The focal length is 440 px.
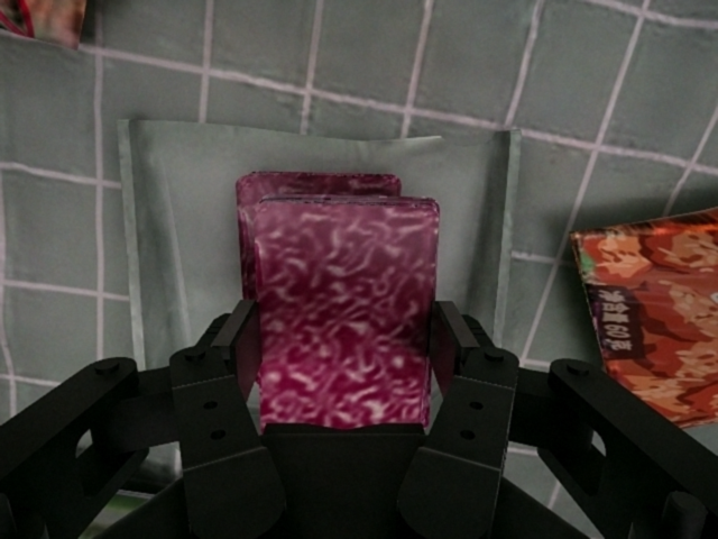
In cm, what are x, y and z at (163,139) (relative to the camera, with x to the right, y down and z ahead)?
(-7.3, -4.9, 16.4)

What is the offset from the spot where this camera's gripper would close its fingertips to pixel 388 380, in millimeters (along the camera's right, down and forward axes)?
(15, 19, 3)

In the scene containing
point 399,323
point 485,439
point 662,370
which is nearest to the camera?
point 485,439

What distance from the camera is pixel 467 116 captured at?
0.536 ft

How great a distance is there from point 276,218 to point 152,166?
0.209ft

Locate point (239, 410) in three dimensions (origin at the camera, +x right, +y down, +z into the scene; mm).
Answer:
(-22, 25, 79)

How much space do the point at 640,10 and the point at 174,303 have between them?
0.683 feet

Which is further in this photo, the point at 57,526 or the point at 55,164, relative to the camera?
the point at 55,164

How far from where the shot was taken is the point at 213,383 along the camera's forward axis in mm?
87

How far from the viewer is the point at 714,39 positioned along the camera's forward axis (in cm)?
15.7

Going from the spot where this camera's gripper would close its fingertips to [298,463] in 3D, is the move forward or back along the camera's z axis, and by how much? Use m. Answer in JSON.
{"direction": "back", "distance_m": 0.077}

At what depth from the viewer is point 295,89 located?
0.163 metres

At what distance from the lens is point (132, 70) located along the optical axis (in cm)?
16.0

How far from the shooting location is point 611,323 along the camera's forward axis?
16.8 cm

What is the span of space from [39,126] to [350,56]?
120 mm

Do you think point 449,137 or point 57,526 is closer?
point 57,526

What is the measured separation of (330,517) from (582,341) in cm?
16.9

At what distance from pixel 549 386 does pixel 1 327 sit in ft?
0.695

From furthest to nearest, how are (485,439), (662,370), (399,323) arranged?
(662,370) > (399,323) > (485,439)

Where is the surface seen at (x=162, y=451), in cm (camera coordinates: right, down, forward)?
(-9.3, 8.6, 20.6)

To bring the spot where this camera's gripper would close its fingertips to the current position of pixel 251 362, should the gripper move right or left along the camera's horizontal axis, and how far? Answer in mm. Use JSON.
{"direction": "left", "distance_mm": 29}

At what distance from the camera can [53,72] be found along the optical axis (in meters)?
0.160

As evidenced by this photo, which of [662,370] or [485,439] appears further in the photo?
[662,370]

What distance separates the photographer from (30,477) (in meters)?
0.074

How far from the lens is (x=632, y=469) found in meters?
0.080

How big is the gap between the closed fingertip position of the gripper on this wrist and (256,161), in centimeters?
7.3
